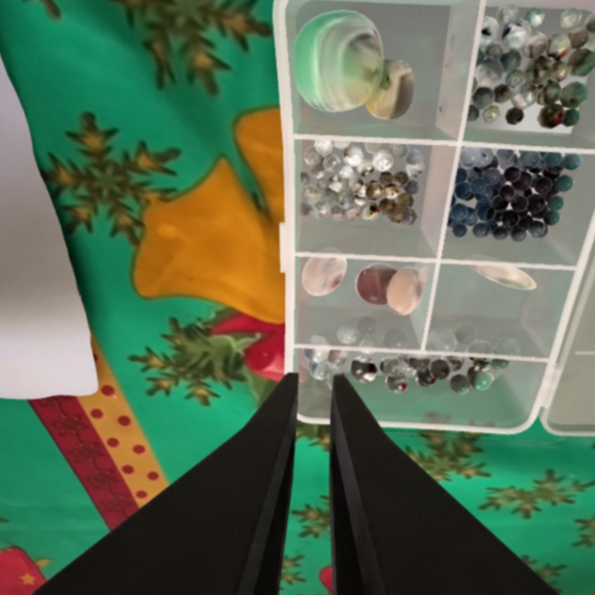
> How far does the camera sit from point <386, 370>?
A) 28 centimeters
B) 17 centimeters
B
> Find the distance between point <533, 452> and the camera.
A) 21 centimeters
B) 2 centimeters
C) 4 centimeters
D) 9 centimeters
A
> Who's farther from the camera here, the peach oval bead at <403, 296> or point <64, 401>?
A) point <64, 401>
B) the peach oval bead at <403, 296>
A
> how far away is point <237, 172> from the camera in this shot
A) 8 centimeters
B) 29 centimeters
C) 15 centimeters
C
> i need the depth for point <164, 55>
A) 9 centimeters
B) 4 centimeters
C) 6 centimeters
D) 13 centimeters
D
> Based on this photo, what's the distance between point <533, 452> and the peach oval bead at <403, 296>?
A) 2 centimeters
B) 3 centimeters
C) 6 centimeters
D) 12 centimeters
D
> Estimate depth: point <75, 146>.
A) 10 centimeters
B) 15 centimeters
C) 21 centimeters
B
